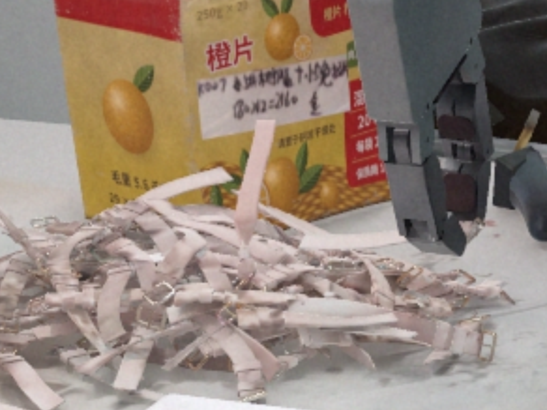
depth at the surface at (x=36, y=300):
3.35 m
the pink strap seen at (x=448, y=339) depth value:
3.33 m
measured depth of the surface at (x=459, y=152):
3.15 m
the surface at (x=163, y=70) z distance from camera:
3.64 m
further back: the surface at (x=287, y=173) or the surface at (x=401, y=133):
the surface at (x=287, y=173)
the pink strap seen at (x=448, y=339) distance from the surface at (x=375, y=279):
0.10 m
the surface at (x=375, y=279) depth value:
3.38 m
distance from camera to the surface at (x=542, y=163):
3.77 m
